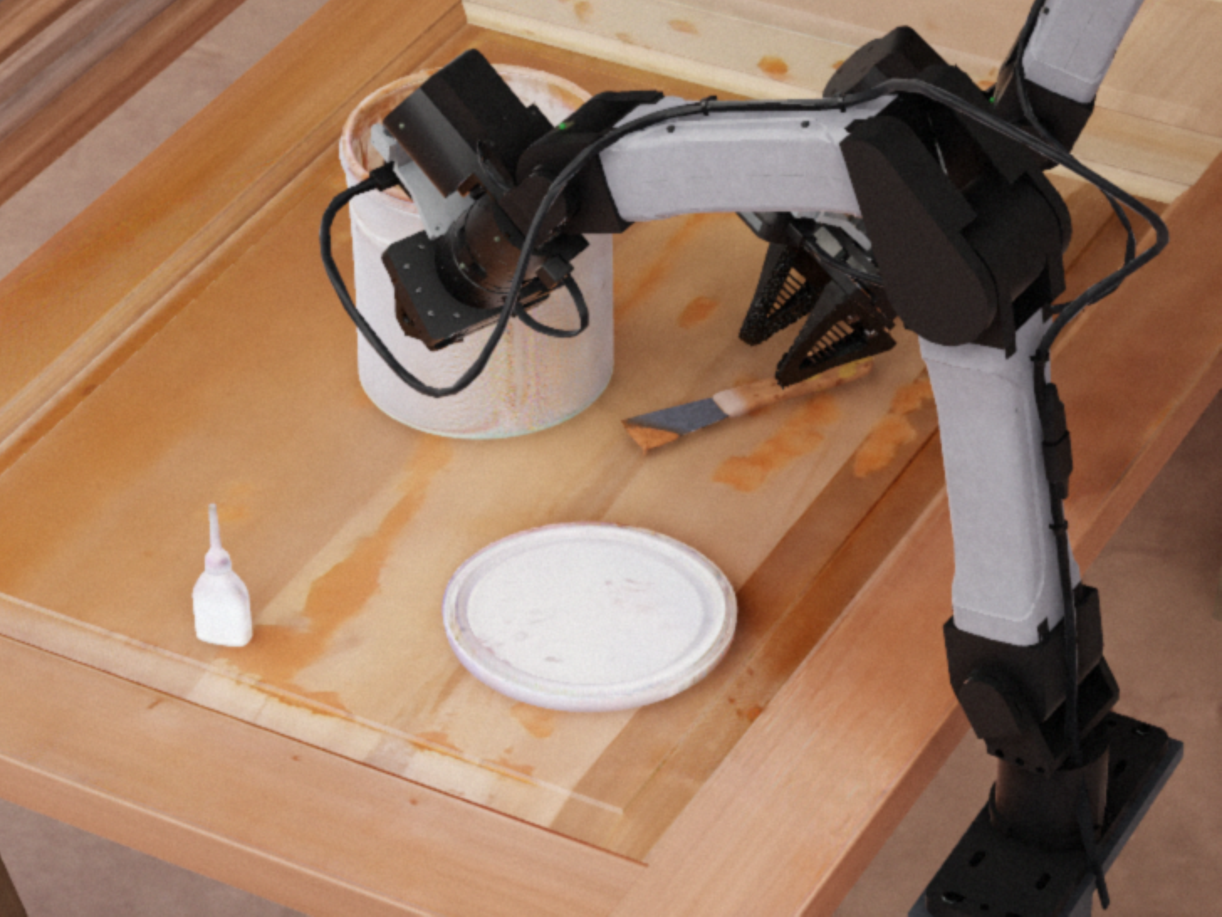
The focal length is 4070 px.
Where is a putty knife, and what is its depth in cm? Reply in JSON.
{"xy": [650, 435], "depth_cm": 271.1}
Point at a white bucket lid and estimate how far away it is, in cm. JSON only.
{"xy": [645, 634], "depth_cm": 253.1}
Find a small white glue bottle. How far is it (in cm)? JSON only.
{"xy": [214, 597], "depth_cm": 254.4}
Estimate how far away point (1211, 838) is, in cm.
354.1
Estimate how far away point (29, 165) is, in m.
3.076
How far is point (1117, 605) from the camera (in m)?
3.809
